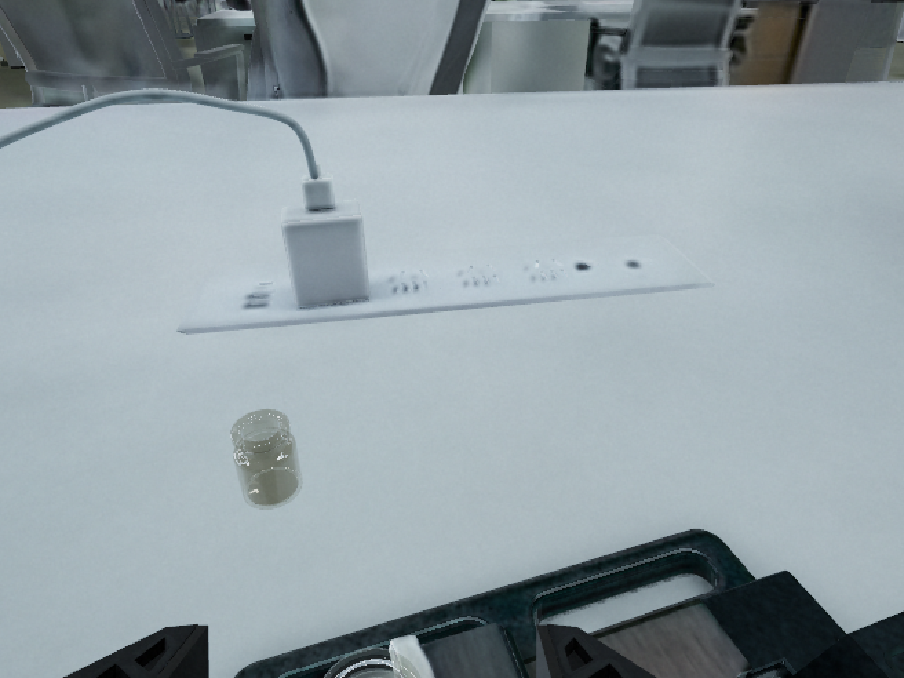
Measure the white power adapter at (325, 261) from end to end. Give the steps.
True span ≈ 5.2 cm
Edges: (320, 209), (330, 304)
Span in pixels = √((330 − 320)² + (304 − 209)²) = 96 px
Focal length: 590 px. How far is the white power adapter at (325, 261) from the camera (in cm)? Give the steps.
Distance from the camera = focal length × true span ÷ span in pixels = 590 × 5.2 ÷ 96 = 32.0 cm
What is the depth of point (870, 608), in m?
0.18
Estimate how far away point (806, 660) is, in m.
0.14
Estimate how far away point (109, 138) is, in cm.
64.1
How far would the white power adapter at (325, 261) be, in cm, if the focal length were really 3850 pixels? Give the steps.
Distance from the camera = focal length × true span ÷ span in pixels = 3850 × 5.2 ÷ 96 = 208.5 cm
